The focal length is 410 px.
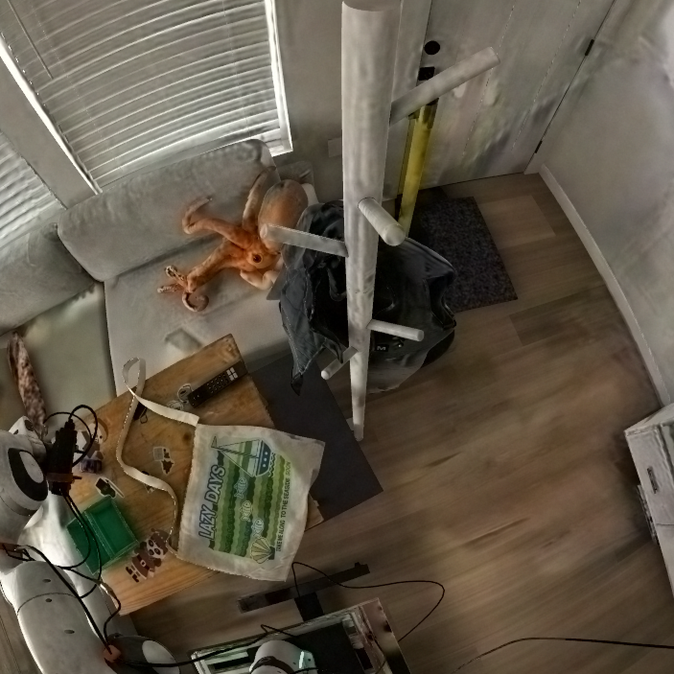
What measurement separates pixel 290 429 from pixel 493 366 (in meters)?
1.066

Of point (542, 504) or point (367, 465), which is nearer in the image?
point (367, 465)

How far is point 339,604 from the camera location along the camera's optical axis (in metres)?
1.567

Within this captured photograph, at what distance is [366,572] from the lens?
1.502 m

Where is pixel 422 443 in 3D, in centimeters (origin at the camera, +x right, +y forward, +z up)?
(38.5, 180.4, -48.4)

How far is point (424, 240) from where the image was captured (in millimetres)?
2133

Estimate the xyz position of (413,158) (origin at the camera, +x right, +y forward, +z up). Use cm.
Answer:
(28.2, 150.8, 70.8)

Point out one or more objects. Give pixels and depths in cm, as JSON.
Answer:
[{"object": "coat stand", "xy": [371, 9], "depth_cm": 20.3}, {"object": "cream tote bag", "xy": [232, 468], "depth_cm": 88.2}, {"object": "remote control", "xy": [236, 373], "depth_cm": 94.9}]

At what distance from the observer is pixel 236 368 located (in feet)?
3.127

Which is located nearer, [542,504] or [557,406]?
[542,504]

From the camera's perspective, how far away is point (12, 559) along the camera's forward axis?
482 millimetres

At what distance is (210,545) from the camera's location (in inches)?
32.33

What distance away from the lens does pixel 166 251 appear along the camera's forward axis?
1670 mm

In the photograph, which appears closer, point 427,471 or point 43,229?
point 43,229

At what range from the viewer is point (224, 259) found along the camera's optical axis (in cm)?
152.1

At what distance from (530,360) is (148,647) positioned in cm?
198.5

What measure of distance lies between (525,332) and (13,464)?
2113 mm

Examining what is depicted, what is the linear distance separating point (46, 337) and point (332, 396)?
136.3 centimetres
